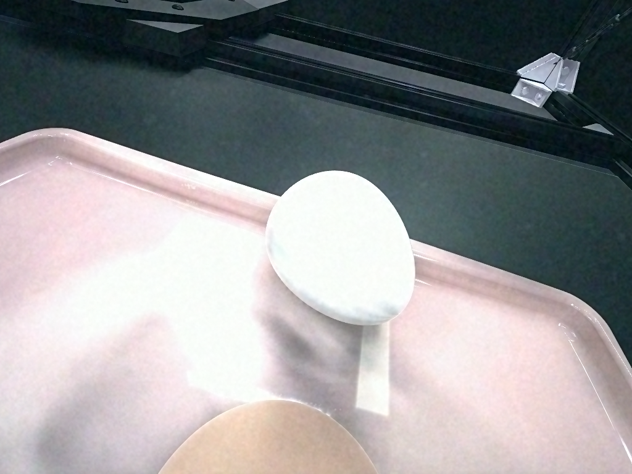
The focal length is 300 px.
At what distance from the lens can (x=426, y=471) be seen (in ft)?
0.225

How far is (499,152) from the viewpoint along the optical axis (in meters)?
0.218

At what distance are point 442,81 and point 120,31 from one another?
316 millimetres

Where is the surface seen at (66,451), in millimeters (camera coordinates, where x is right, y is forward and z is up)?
(-50, 60, -43)

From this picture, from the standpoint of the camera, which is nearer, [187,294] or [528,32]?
[187,294]

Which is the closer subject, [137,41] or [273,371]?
[273,371]

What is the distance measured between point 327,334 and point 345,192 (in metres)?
0.042

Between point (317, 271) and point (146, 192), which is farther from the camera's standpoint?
point (146, 192)

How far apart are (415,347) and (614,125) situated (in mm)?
312

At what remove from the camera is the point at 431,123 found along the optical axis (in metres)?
0.239

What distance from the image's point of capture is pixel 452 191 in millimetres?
167

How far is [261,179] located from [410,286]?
93mm

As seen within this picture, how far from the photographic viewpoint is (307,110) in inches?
8.29

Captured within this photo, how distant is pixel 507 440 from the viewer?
0.250 feet

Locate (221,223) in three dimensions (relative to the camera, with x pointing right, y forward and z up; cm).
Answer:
(-3.6, 11.3, 0.5)

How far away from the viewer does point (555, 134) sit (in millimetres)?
228

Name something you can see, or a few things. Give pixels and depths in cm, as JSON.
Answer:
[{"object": "pale egg", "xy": [320, 236], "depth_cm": 7.0}]

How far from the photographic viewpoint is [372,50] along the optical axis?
36.1cm
